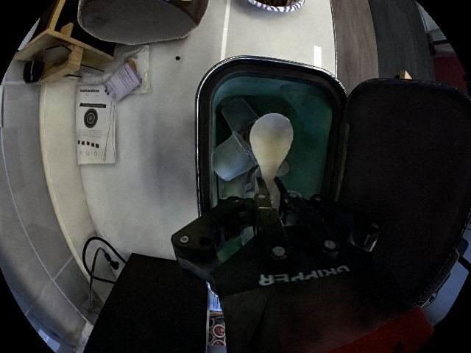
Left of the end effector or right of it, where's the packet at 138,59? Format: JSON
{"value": "left"}
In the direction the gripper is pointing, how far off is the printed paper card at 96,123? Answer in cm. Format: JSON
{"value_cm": 15.6}
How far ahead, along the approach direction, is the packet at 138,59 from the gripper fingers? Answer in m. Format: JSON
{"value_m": 0.171}
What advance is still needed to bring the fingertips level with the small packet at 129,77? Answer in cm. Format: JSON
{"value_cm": 16.2}
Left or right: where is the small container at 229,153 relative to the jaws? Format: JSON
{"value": "left"}
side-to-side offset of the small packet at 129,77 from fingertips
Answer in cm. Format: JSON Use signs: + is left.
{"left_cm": 23.5}
